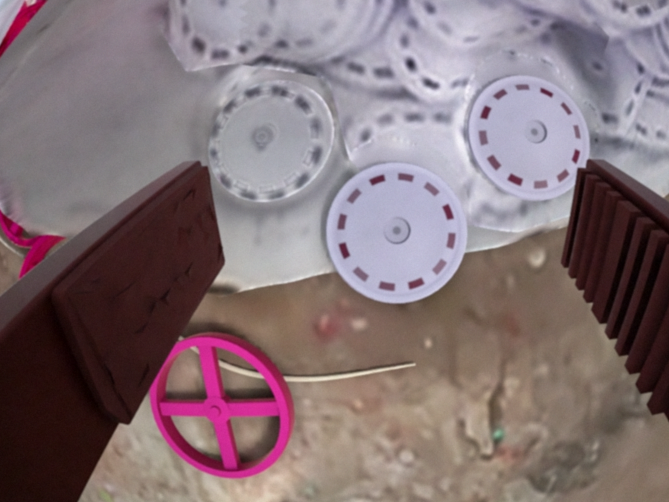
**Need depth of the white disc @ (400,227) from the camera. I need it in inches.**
Around 6.0 in.

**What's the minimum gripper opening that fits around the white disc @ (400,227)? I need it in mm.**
52 mm wide.

